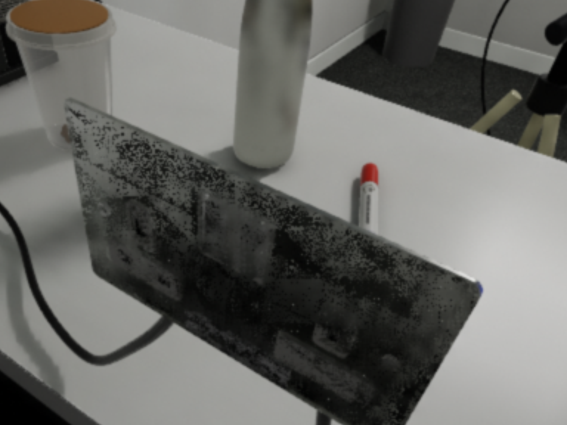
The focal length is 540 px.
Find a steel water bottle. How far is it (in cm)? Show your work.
Location: (262, 87)
Edge pixels: (239, 48), (308, 55)
Apparent size = √((308 − 239)² + (55 − 48)²) = 69 px
Actual size ≈ 6.7 cm
Distance = focal length × actual size ÷ apparent size = 540 × 6.7 ÷ 69 = 52.4 cm
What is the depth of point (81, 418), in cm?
38.0
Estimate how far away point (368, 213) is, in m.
0.523
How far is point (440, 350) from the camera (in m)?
0.150
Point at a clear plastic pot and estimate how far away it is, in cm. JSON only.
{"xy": [49, 47], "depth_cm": 50.1}
